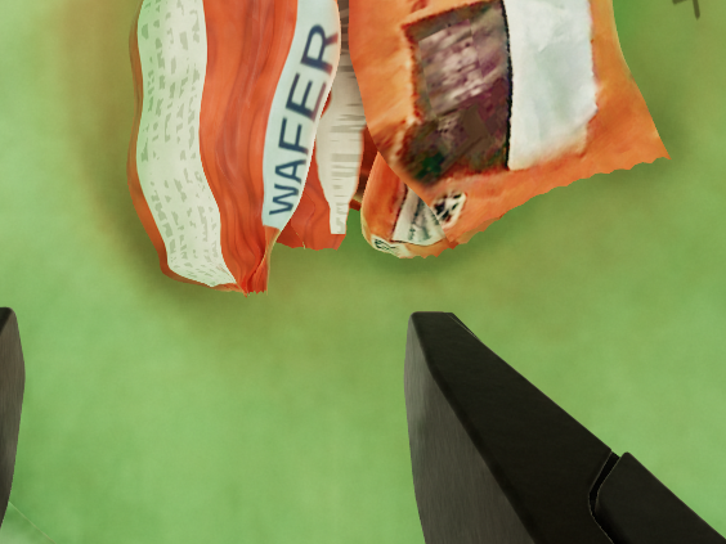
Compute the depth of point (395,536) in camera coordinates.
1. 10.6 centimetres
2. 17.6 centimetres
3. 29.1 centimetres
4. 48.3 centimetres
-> 2
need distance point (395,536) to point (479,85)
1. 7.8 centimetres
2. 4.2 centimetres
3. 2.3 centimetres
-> 1
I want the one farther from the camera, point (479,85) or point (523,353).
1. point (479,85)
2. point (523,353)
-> 2
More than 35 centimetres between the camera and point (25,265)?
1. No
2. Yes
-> 1
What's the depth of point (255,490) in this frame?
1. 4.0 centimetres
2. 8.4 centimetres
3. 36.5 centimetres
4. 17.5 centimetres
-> 4
